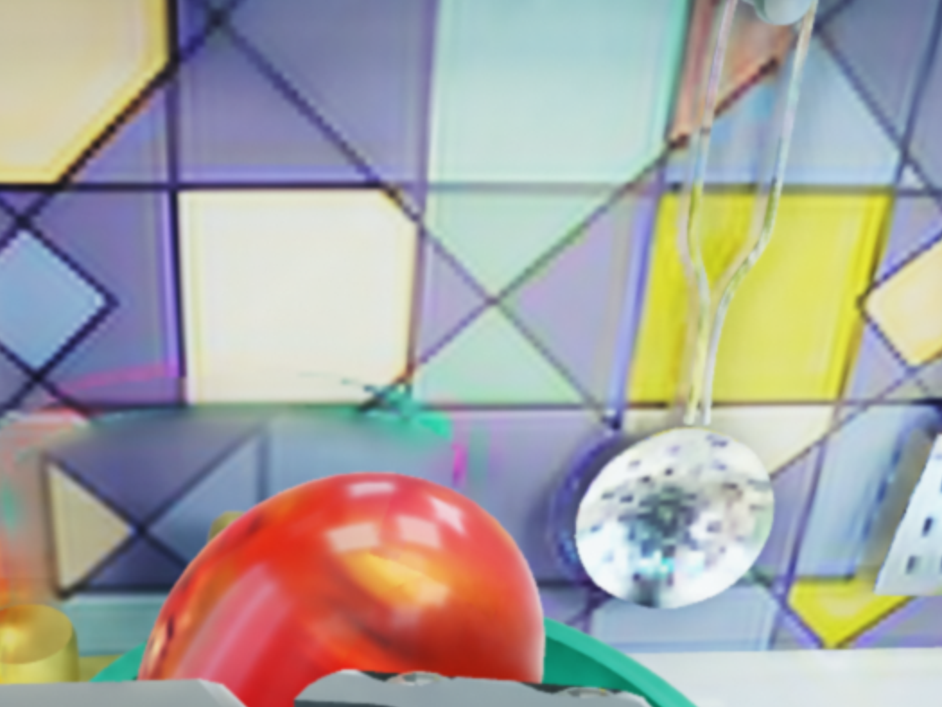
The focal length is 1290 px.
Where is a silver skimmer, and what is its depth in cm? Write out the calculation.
Position in the image: (677, 481)
Opposite edges: (583, 564), (765, 473)
Span in the image = √((765 − 583)² + (564 − 473)²) = 203 px
Real span ≈ 4.6 cm
Depth = focal length × real span ÷ span in the image = 1290 × 4.6 ÷ 203 = 29.2 cm
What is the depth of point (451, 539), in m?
0.127
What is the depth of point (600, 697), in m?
0.071
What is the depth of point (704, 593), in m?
0.313
